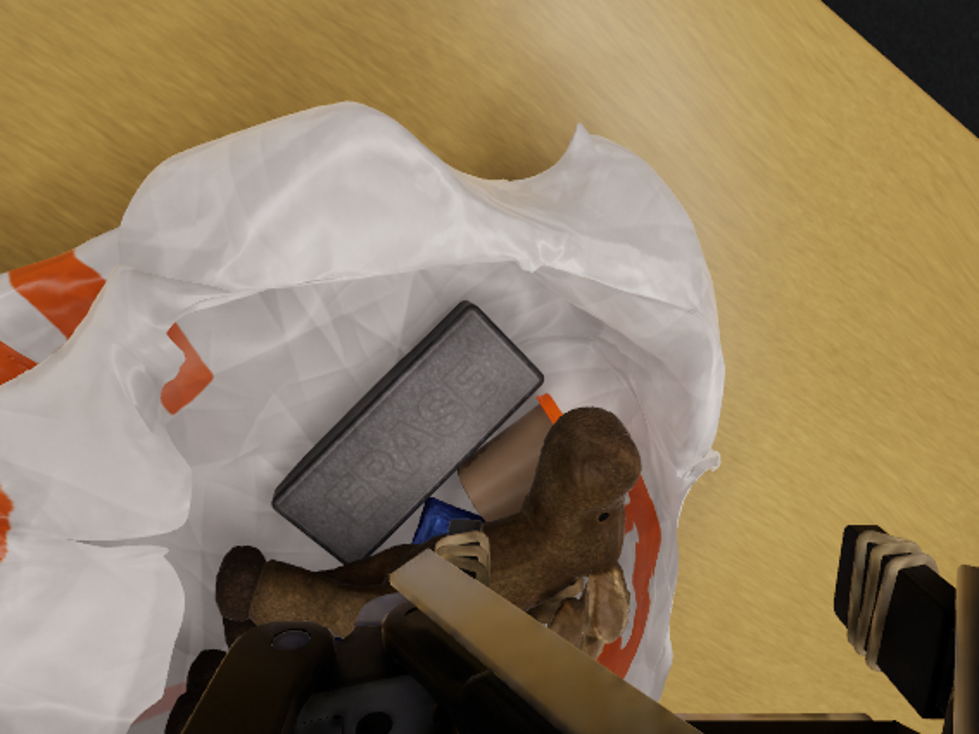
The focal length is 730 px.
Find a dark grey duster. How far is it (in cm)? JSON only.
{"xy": [434, 420], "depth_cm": 32.4}
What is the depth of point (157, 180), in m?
0.235
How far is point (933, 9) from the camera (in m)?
1.444
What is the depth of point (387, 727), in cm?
10.9
